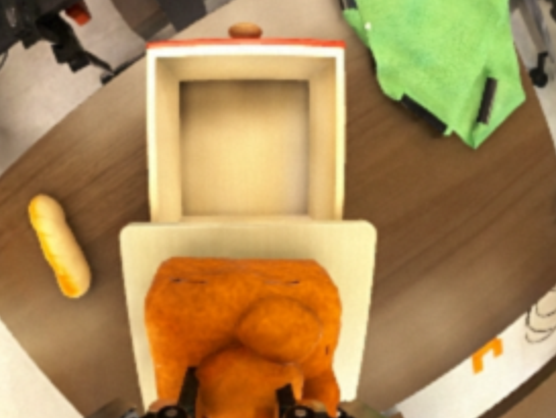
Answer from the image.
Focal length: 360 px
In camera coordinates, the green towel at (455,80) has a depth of 292 mm.
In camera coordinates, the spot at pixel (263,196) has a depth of 290 mm.
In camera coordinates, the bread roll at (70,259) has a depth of 279 mm.
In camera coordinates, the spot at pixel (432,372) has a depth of 364 mm.
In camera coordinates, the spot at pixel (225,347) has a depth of 151 mm.
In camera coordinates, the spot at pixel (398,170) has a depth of 314 mm.
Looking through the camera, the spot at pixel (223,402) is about 135 mm away.
